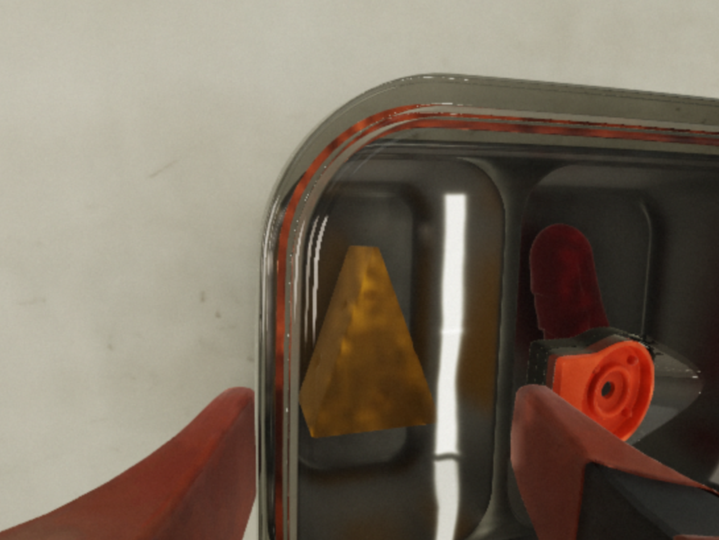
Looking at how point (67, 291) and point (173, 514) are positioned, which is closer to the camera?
point (173, 514)

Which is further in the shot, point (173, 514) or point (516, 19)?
point (516, 19)

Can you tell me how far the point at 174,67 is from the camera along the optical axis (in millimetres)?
186

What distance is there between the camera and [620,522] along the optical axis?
73 mm

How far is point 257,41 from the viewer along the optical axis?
0.193 meters

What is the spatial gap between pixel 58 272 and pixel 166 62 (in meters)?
0.084

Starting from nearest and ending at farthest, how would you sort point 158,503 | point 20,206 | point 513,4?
point 158,503 → point 20,206 → point 513,4

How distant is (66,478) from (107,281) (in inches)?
3.00

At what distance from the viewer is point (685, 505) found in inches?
2.76

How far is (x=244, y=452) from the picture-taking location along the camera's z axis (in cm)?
10.7

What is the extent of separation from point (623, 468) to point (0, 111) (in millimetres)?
203

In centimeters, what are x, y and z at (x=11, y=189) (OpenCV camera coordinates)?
(-11.9, -2.7, 17.5)

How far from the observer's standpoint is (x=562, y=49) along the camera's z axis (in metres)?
0.232

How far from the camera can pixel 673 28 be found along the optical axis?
24.8 centimetres

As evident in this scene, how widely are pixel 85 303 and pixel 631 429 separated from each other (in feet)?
0.603

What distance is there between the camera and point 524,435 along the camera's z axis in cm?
11.1

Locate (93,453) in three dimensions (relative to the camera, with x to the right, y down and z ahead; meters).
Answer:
(-0.101, 0.069, 0.194)

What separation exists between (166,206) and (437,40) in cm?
12.8

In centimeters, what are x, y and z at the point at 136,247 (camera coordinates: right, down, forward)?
(-8.2, -0.8, 19.0)

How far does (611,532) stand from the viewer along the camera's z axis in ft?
0.249

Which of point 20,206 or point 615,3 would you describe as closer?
point 20,206

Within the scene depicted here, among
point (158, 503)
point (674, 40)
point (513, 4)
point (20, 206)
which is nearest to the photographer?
point (158, 503)

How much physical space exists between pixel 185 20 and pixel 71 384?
0.139 m
